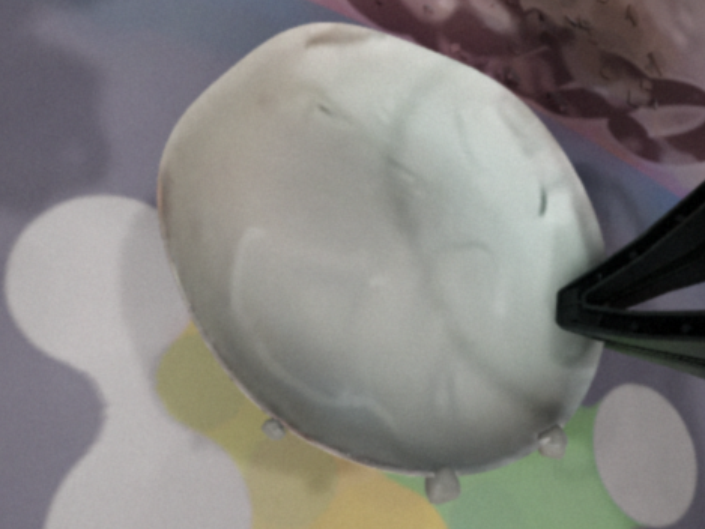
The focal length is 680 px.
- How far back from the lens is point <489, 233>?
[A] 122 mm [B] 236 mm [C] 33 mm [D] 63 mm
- B
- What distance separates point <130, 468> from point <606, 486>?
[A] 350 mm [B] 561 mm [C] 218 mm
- C
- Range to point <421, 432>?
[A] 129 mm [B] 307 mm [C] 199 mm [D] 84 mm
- C
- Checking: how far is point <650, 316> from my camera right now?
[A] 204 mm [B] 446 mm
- A
